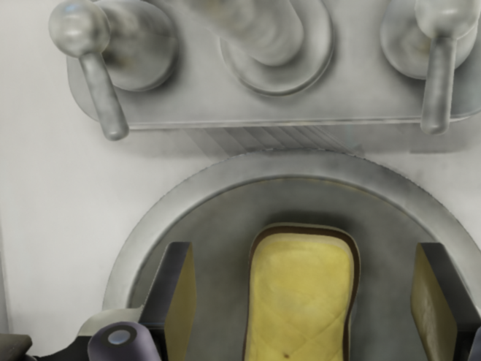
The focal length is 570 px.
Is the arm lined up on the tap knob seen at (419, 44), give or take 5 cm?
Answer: No
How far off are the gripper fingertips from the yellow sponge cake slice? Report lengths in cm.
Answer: 9.2 cm
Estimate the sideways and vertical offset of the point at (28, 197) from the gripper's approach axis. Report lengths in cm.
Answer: 11.1 cm left and 1.5 cm down
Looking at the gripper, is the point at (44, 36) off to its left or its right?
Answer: Left
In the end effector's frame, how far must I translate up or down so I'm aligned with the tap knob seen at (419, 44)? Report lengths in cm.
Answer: 5.5 cm up
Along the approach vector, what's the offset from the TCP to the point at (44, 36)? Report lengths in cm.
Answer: 9.4 cm
